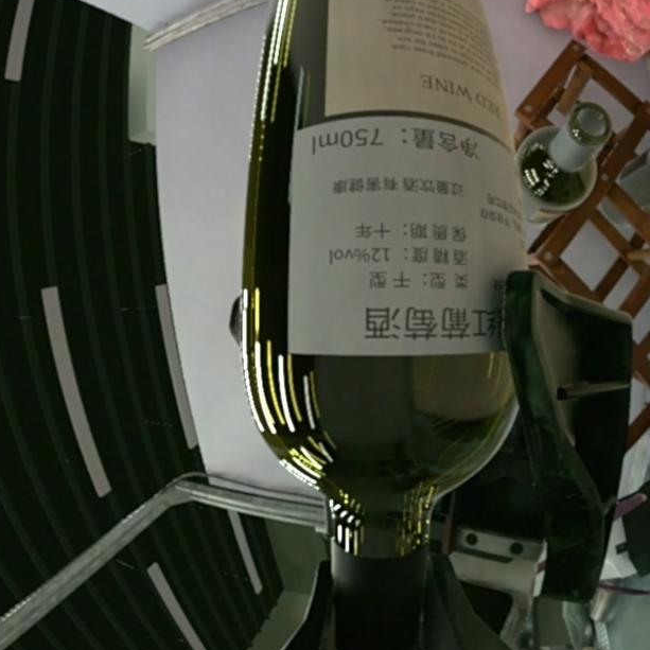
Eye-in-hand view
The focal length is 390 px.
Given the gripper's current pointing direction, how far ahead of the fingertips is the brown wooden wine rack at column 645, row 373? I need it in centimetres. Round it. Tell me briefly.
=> Around 22 cm to go.
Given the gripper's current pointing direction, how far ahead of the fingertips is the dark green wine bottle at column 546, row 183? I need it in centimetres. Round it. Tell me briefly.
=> Around 19 cm to go.
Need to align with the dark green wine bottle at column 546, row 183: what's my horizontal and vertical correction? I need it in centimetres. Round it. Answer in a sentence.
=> You'd go 15 cm to the right and 17 cm up.
